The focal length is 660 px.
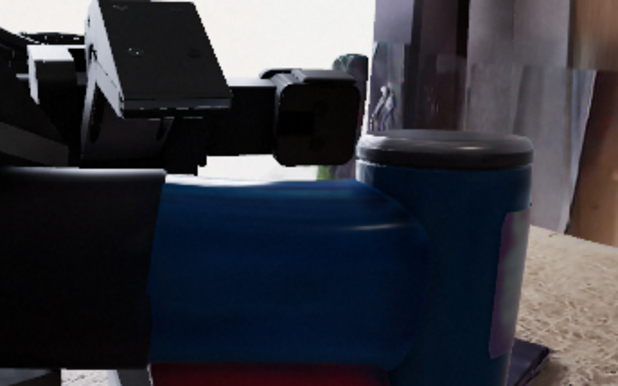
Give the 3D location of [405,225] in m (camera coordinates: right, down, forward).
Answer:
(0.022, 0.007, 0.149)

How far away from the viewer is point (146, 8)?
0.176 meters

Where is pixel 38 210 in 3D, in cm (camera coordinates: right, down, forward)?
(-5.8, 0.4, 14.0)

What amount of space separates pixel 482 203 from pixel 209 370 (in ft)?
0.245

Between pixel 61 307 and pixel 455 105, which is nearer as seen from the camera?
pixel 61 307

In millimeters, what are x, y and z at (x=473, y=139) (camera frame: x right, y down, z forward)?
(38, -12, 151)

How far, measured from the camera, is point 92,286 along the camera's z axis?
0.466ft

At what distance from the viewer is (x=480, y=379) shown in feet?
0.517

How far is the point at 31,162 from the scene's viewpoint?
0.148 m

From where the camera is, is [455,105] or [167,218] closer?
[167,218]

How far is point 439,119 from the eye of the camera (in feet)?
6.243

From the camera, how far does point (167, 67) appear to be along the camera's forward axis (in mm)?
161

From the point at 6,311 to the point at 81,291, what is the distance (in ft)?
0.053

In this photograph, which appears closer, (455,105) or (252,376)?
(252,376)

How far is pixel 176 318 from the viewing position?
14.7 centimetres

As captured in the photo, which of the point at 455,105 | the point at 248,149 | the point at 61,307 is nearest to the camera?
the point at 61,307

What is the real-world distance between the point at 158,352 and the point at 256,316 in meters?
0.025

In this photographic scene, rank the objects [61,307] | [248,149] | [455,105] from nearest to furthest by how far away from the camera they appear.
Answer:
[61,307] → [248,149] → [455,105]

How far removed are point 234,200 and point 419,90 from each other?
1.866 m

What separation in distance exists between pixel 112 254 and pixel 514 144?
93mm

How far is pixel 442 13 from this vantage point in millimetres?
1871

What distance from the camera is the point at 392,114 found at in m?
1.828

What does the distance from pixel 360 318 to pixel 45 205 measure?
0.243ft
